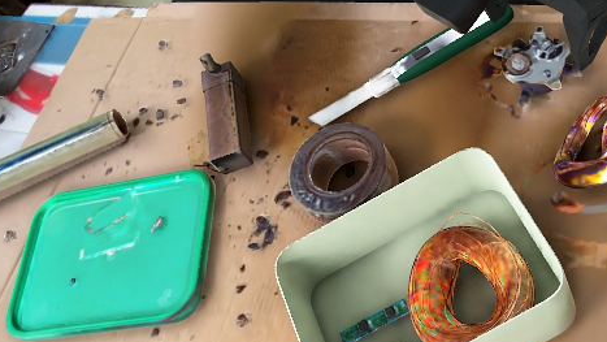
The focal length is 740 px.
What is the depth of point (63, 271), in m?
0.674
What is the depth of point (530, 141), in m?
0.606
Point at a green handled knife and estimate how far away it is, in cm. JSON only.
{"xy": [425, 55], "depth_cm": 66.6}
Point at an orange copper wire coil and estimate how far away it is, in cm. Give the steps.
Pixel: (426, 289)
Edges: (408, 307), (516, 248)
Apparent size = √((516 - 408)² + (307 - 248)²) = 123 px
Actual size ≈ 8.9 cm
Depth = focal length × actual size / apparent size = 740 × 8.9 / 123 = 53.5 cm
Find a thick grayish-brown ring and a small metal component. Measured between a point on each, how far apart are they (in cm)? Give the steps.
Thick grayish-brown ring: at (333, 155), depth ≈ 63.5 cm
Small metal component: at (546, 61), depth ≈ 61.4 cm
Offset in the image plane ≈ 19.5 cm
Depth offset = 63.5 - 61.4 = 2.1 cm
Total distance = √(offset in the image plane² + depth offset²) = √(19.5² + 2.1²) = 19.6 cm
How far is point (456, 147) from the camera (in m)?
0.624
